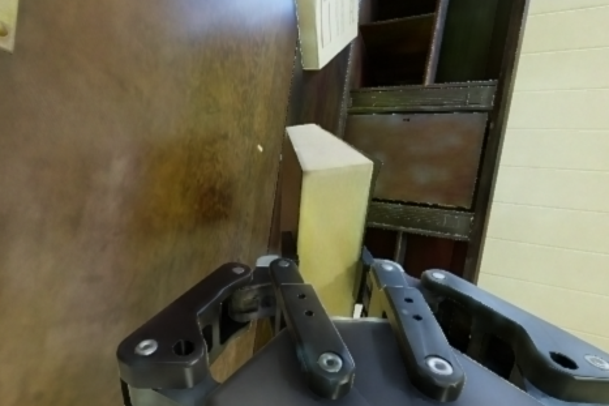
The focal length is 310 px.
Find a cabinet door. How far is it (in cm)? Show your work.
Location: (424, 145)
Opposite edges: (415, 113), (415, 202)
Span in pixels = 202 - 113 = 89 px
Physical span: about 15.3 cm
Depth = focal length * physical span / span in pixels = 310 * 15.3 / 89 = 53.3 cm
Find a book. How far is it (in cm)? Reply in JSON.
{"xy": [335, 221], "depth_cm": 13.3}
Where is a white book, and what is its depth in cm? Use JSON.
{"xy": [333, 18], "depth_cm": 39.9}
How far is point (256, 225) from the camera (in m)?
0.358
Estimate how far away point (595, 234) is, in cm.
62.7
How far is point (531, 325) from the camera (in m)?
0.093
